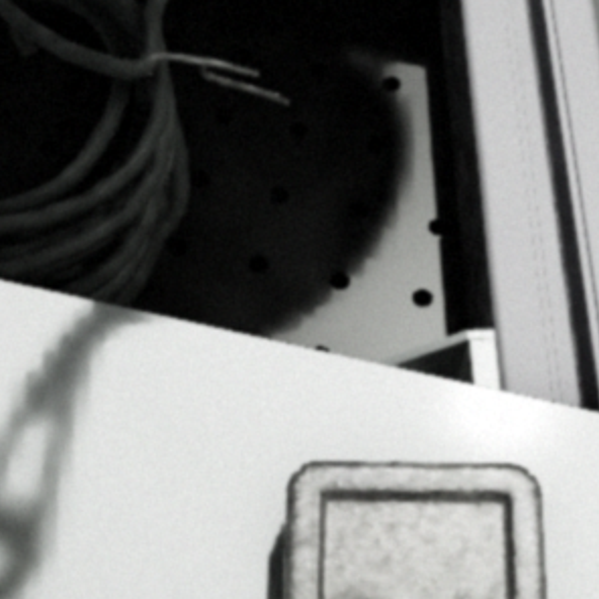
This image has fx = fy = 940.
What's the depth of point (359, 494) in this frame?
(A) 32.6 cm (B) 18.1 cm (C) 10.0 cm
B
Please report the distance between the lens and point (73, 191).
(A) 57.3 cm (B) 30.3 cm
B
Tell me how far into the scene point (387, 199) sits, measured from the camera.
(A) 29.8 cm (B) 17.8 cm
A
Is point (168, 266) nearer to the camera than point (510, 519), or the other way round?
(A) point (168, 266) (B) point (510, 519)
B
